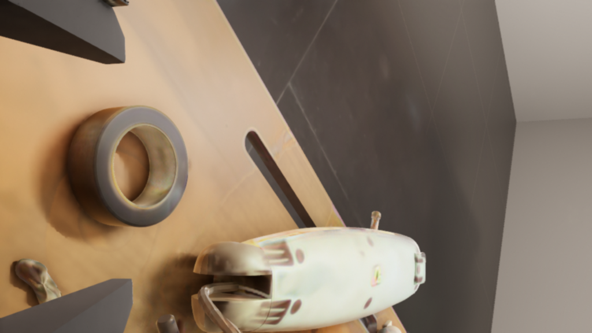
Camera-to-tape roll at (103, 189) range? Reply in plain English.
Along the camera's viewing axis, the tape roll at (103, 189) is 8.4 inches out.

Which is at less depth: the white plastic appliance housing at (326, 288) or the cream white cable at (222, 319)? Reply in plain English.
Depth-wise, of the white plastic appliance housing at (326, 288) and the cream white cable at (222, 319), the nearer is the cream white cable.

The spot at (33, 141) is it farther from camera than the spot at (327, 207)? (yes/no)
no

